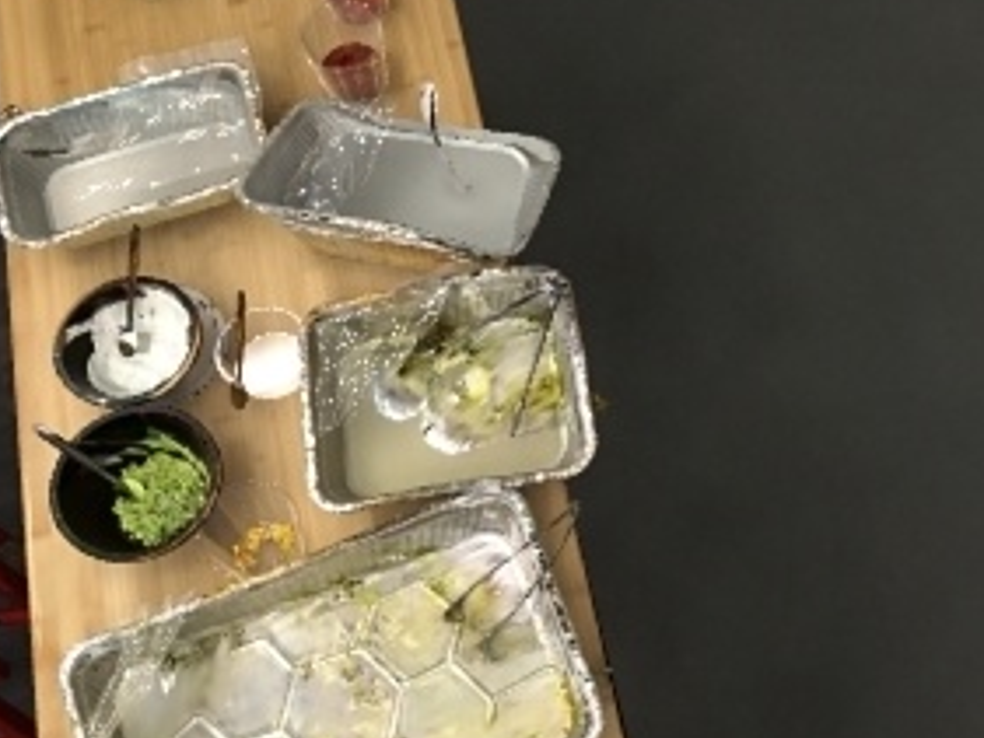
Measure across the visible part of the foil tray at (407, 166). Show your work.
Physical span ≈ 21.6 cm
Edge pixels: (357, 261), (437, 101)
Span in the image = sqrt((437 - 357)^2 + (261 - 101)^2) = 179 px
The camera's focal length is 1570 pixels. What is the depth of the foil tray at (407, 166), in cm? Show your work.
Depth = focal length * physical span / span in the image = 1570 * 21.6 / 179 = 189.5 cm
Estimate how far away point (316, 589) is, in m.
1.716
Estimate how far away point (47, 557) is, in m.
1.753
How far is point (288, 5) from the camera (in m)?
2.075
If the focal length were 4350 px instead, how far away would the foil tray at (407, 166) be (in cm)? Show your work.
Depth = focal length * physical span / span in the image = 4350 * 21.6 / 179 = 524.9 cm
